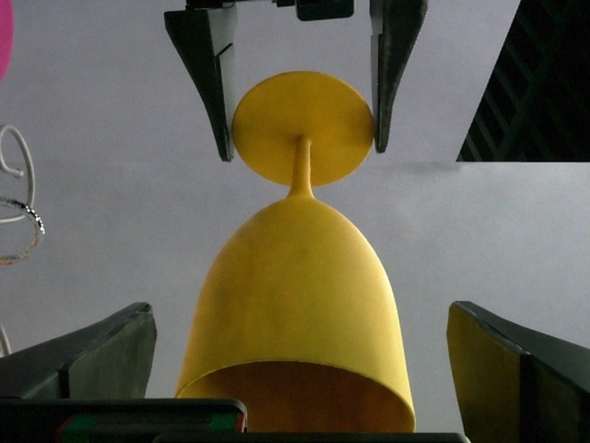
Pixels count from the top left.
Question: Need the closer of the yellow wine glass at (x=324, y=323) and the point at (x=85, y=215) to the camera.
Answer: The yellow wine glass at (x=324, y=323)

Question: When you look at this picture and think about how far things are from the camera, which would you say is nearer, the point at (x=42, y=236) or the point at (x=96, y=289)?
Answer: The point at (x=42, y=236)

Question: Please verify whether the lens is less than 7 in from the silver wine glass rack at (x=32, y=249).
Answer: No

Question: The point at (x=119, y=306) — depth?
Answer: Around 31.0 in

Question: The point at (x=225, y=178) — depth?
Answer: Around 39.3 in

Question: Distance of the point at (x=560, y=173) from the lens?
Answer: Around 44.5 in

